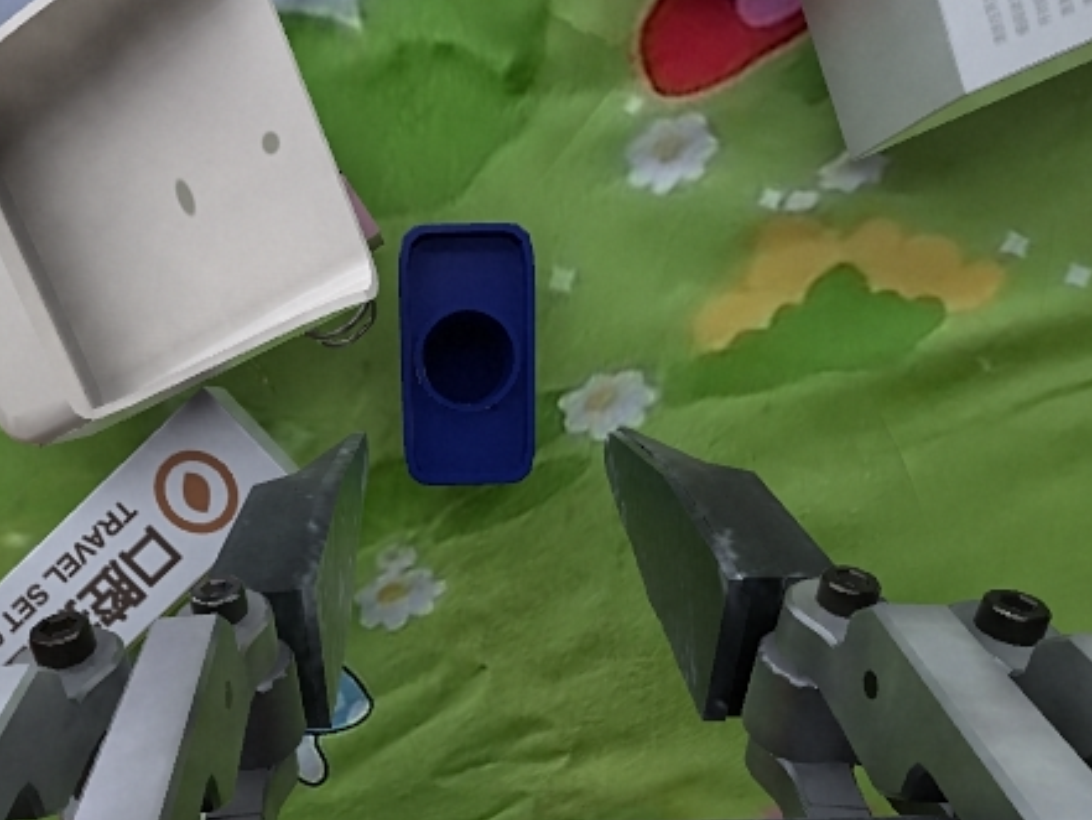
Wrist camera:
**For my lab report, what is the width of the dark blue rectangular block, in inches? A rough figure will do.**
1

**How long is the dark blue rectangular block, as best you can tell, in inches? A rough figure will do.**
2

